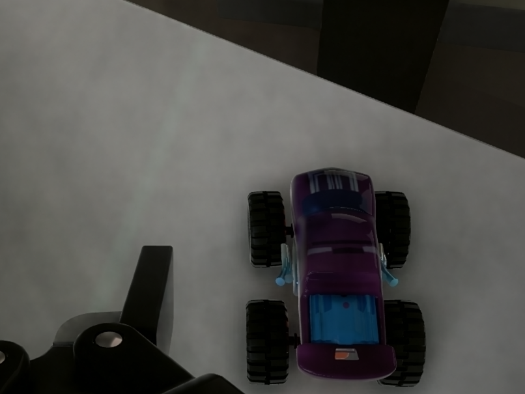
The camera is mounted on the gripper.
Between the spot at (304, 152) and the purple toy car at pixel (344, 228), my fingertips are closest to the purple toy car at pixel (344, 228).
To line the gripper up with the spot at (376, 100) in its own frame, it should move 29 mm right and 15 mm up.
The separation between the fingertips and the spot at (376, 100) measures 125 mm.
